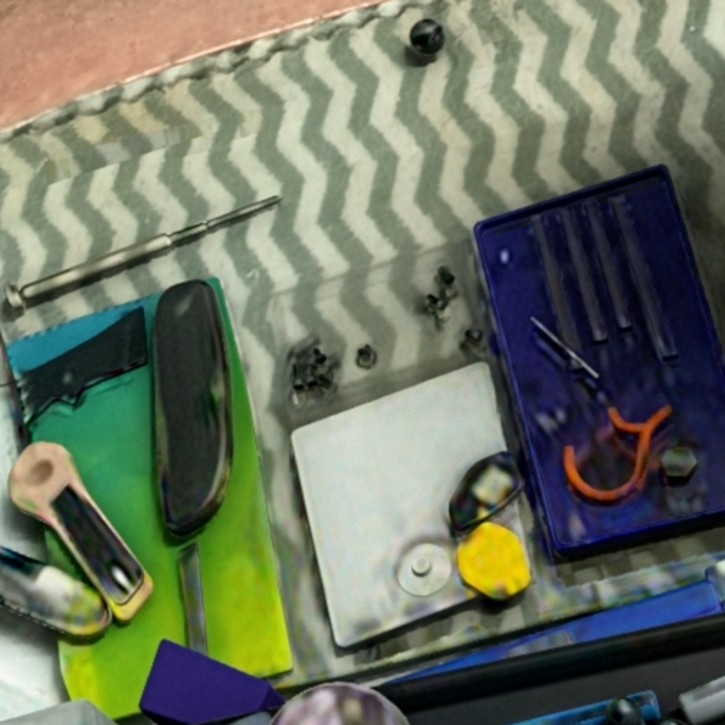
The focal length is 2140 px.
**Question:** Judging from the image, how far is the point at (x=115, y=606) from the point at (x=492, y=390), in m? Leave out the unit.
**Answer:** 0.140

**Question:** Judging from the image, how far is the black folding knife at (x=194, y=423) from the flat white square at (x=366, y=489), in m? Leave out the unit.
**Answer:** 0.063

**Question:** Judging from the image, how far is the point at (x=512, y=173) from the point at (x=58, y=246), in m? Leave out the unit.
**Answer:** 0.165

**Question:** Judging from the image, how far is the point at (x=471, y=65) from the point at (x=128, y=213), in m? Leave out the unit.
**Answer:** 0.132

